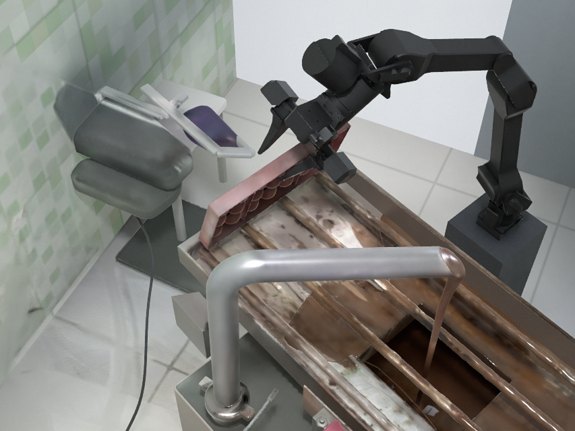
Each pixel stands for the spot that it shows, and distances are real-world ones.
A straight line from the spot at column 493, row 147 to the spot at column 41, row 1 would be 1.2 m long.
Along the camera's viewing axis, the spot at column 493, row 147 is 1.5 m out.
In camera coordinates, the spot at column 313, row 421 has a depth of 1.2 m.
